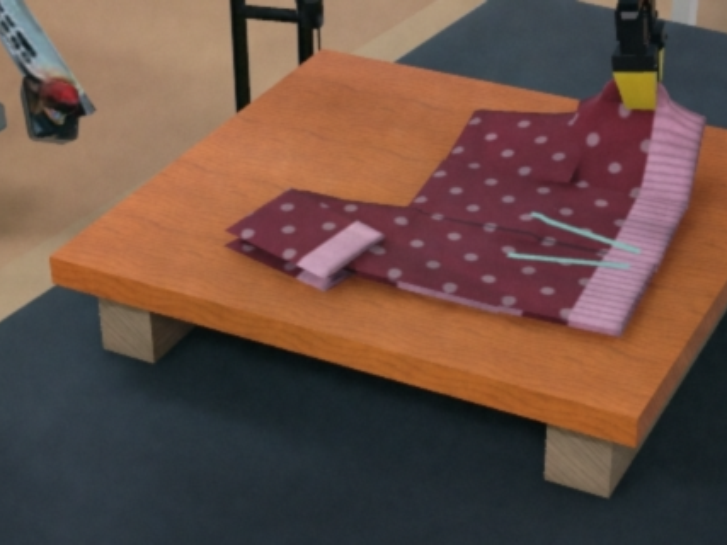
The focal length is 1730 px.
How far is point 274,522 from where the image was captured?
3.218 ft

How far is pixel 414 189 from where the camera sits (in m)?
1.158

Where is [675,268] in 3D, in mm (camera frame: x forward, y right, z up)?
(1066, 193, 3)

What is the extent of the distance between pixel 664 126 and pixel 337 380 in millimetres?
274

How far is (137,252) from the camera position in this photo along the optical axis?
109.1 centimetres

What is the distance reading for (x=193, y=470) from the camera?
1022 millimetres

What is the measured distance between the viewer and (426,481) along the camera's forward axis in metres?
1.011

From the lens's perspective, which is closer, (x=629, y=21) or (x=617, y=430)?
(x=617, y=430)

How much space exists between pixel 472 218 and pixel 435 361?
0.146 meters

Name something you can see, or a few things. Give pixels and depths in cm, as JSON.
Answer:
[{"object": "short trousers", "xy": [506, 200], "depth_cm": 111.4}]

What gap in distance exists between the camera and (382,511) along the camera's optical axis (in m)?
0.987

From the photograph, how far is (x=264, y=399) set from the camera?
3.557 feet

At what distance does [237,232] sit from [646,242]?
0.255 m

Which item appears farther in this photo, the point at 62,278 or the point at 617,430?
the point at 62,278

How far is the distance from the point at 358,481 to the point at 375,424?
56 millimetres

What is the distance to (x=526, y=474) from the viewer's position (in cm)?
101.5

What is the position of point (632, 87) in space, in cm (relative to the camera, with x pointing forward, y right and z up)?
(112.8, 17.6, 12.1)

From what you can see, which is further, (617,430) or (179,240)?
(179,240)
